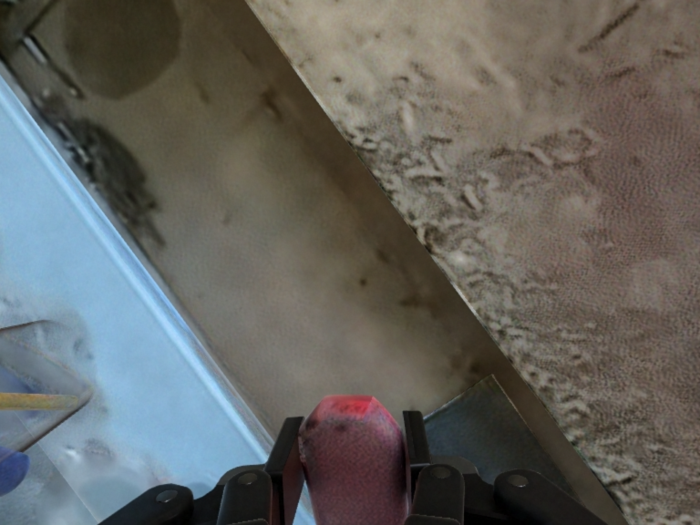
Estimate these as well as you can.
For this image, determine the depth of the point at (x=12, y=209). [inches]
Answer: ~8.5 inches.
How far away from the viewer does the point at (x=239, y=512) sit (inches)?
Answer: ~3.9 inches.
how far behind the point at (x=350, y=451), depth-wise, is the point at (x=71, y=246) (inches)?
Answer: ~2.9 inches.
Which of these is closer to the viewer: the point at (x=460, y=464) or the point at (x=27, y=216)?
Answer: The point at (x=460, y=464).
Say whether the point at (x=140, y=450) is located less than 17 inches from the camera that shot this.
Answer: Yes.
